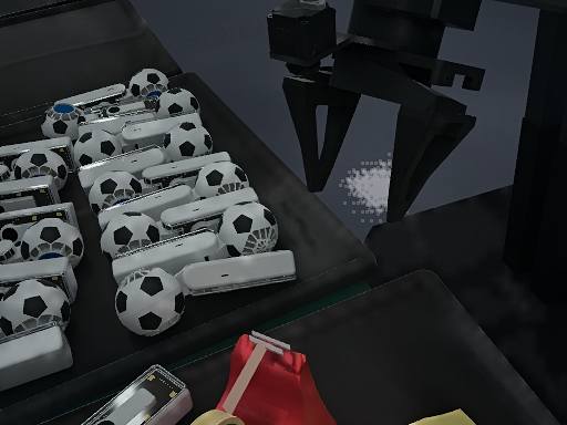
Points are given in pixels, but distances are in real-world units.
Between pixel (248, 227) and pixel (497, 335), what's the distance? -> Around 73.8 centimetres
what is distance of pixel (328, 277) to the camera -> Around 60.3 centimetres
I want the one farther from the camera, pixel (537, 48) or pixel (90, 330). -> Pixel (537, 48)
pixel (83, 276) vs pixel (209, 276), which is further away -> Pixel (83, 276)
